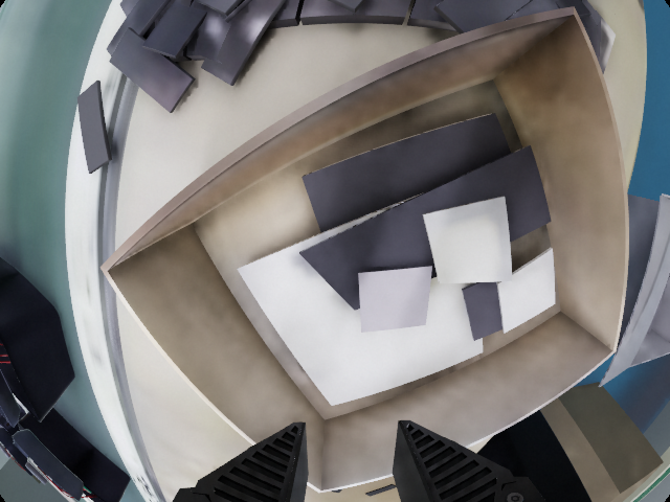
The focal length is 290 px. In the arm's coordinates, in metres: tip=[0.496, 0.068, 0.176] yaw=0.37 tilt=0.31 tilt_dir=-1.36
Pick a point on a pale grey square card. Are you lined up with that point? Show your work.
Pale grey square card: pixel (389, 296)
Going straight down, the gripper lands at: (352, 338)
Offset right in the image ≈ 0.019 m
Offset up in the image ≈ 0.031 m
Image right, in the arm's axes = (cos(yaw), sin(yaw)) = (cos(0.37), sin(0.37)) = (0.932, 0.362)
Image up, in the arm's axes = (-sin(yaw), cos(yaw)) = (-0.362, 0.932)
Move = offset right × image right + offset up × image up = 0.019 × (0.932, 0.362) + 0.031 × (-0.362, 0.932) = (0.006, 0.036) m
Target = tip + move = (0.496, 0.068) + (0.006, 0.036) = (0.502, 0.104) m
Length of the move = √(0.006² + 0.036²) = 0.036 m
Lined up (within 0.02 m)? 0.036 ≥ 0.02, so no
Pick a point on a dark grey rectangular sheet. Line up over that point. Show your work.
Dark grey rectangular sheet: pixel (412, 180)
Going straight down, the gripper lands at: (352, 338)
Offset right in the image ≈ 0.028 m
Offset up in the image ≈ 0.091 m
Image right, in the arm's axes = (cos(yaw), sin(yaw)) = (cos(0.37), sin(0.37)) = (0.932, 0.362)
Image up, in the arm's axes = (-sin(yaw), cos(yaw)) = (-0.362, 0.932)
Move = offset right × image right + offset up × image up = 0.028 × (0.932, 0.362) + 0.091 × (-0.362, 0.932) = (-0.007, 0.095) m
Target = tip + move = (0.496, 0.068) + (-0.007, 0.095) = (0.489, 0.163) m
Length of the move = √((-0.007)² + 0.095²) = 0.095 m
Lined up to begin with (within 0.02 m)? 0.095 ≥ 0.02, so no
